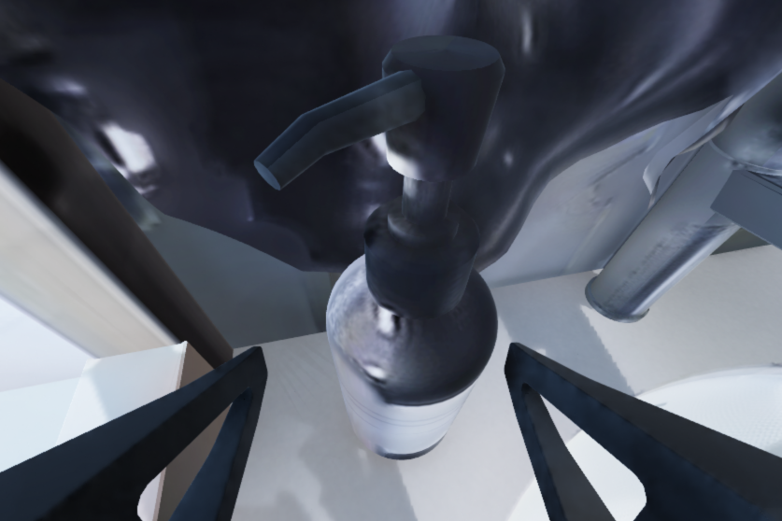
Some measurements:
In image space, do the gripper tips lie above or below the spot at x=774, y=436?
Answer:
Above.
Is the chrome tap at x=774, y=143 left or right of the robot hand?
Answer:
Right.
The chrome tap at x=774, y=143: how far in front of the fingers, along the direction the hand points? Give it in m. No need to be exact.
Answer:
0.05m.
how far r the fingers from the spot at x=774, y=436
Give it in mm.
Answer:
349mm.
